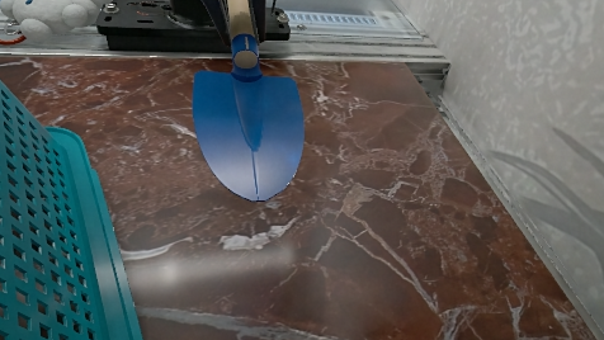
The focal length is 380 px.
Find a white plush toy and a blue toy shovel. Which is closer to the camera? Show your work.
White plush toy: at (50, 4), depth ~ 38.1 cm
Blue toy shovel: at (230, 108), depth ~ 21.4 cm
Depths: 21.4 < 38.1
Answer: blue toy shovel
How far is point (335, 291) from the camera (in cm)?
24.4
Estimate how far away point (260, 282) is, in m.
0.240
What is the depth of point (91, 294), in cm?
20.5
